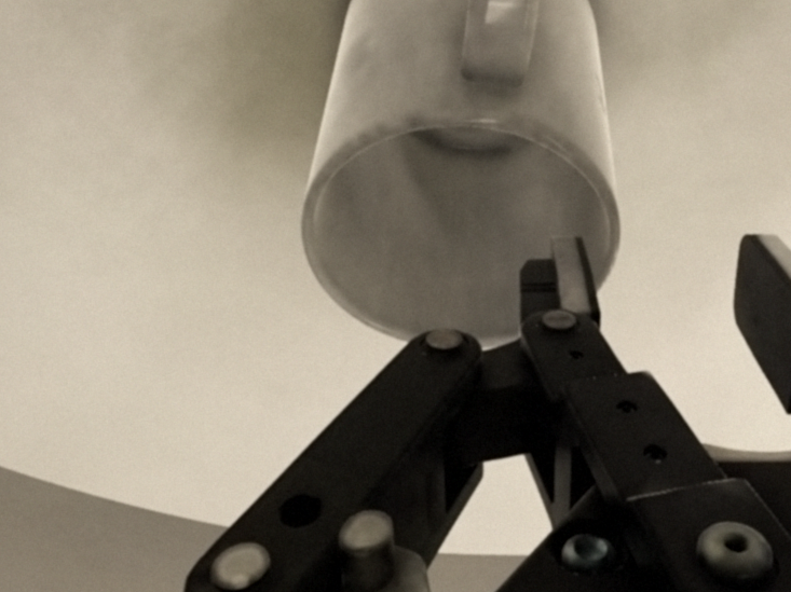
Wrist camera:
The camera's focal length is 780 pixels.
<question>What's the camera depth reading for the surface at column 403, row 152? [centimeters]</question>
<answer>Roughly 26.6 centimetres.</answer>
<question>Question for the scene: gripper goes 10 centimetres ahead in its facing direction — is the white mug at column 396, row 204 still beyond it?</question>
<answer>Nope.</answer>
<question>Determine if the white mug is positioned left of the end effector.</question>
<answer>Yep.</answer>
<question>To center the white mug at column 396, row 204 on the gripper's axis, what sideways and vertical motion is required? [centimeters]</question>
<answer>6.7 centimetres left; 1.3 centimetres down.</answer>
